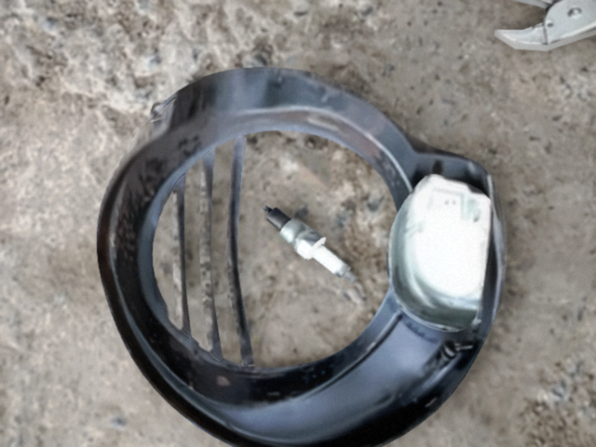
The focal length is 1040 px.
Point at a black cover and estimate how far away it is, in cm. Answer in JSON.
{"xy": [316, 413], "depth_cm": 70.8}
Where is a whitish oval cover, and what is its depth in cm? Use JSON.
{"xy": [450, 224], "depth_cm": 71.4}
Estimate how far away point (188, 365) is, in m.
0.72
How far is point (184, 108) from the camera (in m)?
0.73
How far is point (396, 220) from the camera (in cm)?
71.6
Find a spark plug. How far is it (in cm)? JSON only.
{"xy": [306, 243], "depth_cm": 73.2}
